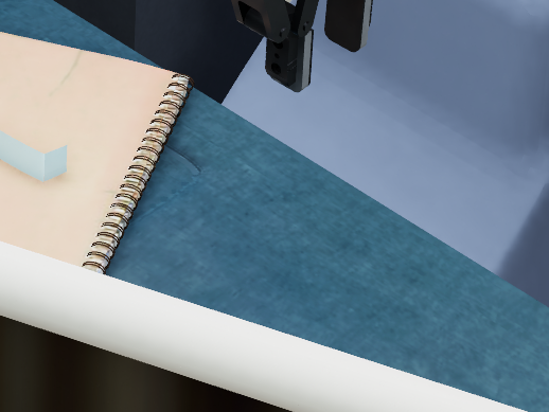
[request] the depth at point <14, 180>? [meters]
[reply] 2.4
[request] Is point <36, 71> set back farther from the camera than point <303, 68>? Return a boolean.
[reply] true
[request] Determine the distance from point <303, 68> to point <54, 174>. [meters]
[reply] 0.3
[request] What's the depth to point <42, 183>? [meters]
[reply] 2.4
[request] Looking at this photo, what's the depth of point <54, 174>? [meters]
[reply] 2.4
